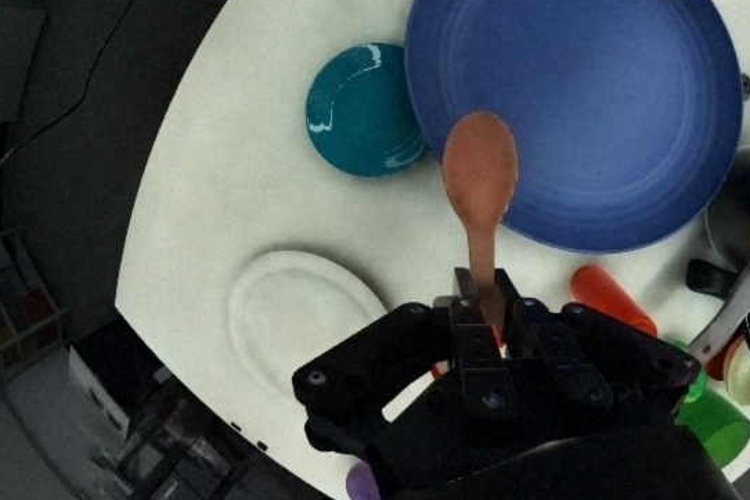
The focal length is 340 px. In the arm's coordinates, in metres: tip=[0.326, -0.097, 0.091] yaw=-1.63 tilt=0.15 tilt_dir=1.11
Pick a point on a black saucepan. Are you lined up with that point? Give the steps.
Black saucepan: at (736, 198)
Going straight down, the gripper lands at: (477, 240)
Offset right in the image ≈ 0.185 m
Offset up in the image ≈ 0.058 m
Image right, in the arm's axes = (cos(yaw), sin(yaw)) = (cos(-1.63), sin(-1.63)) = (-0.059, -0.998)
Image up, in the arm's axes = (-sin(yaw), cos(yaw)) = (0.998, -0.059)
Move = offset right × image right + offset up × image up = 0.185 × (-0.059, -0.998) + 0.058 × (0.998, -0.059) = (0.047, -0.188) m
New position = tip + move = (0.326, -0.097) + (0.047, -0.188) = (0.373, -0.285) m
Length of the move = √(0.047² + (-0.188)²) = 0.194 m
Lined up (within 0.02 m)? 0.194 ≥ 0.02, so no
